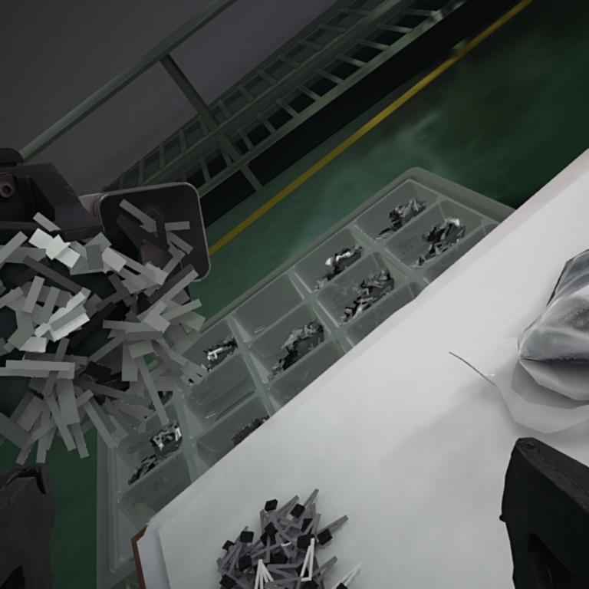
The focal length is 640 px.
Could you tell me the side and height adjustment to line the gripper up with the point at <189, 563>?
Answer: Needs 5 cm to the left and 24 cm down to point at the point at <189, 563>.
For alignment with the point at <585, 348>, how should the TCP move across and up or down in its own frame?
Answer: Aligning the claw with the point at <585, 348> in gripper coordinates takes 13 cm to the right and 7 cm down.
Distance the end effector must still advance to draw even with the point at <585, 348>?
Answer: Around 14 cm forward.
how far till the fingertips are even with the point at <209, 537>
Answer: Roughly 19 cm ahead of the tips.
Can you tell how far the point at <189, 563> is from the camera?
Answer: About 37 cm from the camera.
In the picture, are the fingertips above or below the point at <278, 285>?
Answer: The fingertips appear below the point at <278, 285> in the picture.
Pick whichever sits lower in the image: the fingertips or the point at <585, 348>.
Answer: The fingertips are lower in the image.
